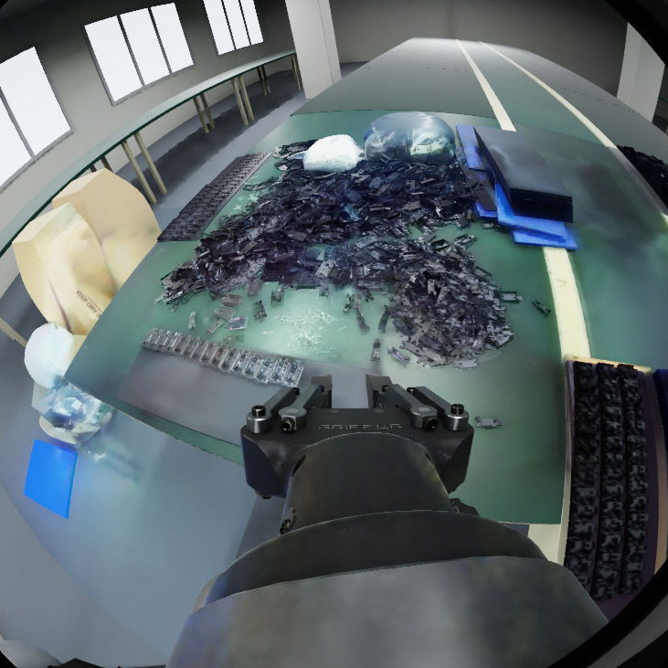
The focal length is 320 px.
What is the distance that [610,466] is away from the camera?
0.239 meters

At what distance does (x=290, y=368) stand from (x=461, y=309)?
0.769 feet

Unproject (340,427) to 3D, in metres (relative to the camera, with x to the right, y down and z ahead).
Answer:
(0.002, 0.037, 0.122)

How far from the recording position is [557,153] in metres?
0.686

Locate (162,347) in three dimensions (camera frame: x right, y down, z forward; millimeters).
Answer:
(-266, 22, 448)

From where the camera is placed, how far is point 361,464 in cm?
7.3

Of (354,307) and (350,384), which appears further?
(354,307)

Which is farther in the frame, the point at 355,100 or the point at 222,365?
the point at 355,100

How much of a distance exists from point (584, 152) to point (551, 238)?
2.093 ft

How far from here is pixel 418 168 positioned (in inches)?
23.28

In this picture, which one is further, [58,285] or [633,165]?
[58,285]

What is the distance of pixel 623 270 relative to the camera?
0.414 meters

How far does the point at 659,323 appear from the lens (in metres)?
0.341

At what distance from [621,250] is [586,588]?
59.1 cm

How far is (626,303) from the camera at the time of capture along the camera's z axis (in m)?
0.376

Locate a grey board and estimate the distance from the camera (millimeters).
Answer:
(149,386), 419 millimeters

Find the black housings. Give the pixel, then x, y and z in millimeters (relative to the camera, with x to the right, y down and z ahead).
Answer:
(634, 497), at (331, 183, 210)

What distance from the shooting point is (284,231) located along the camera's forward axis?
21.64 inches

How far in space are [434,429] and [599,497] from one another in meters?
0.301
